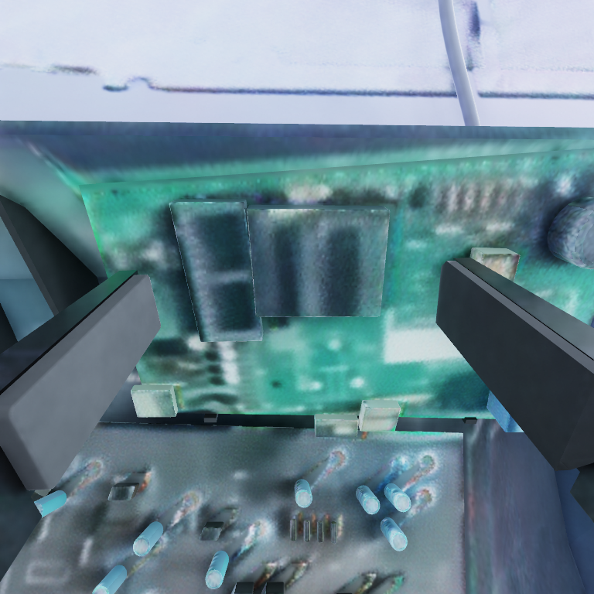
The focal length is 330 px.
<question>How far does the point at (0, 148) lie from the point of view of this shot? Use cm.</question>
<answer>~6.9 centimeters.</answer>
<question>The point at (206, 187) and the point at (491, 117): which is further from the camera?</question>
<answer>The point at (491, 117).</answer>
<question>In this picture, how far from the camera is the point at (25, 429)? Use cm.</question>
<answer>~3.9 centimeters.</answer>
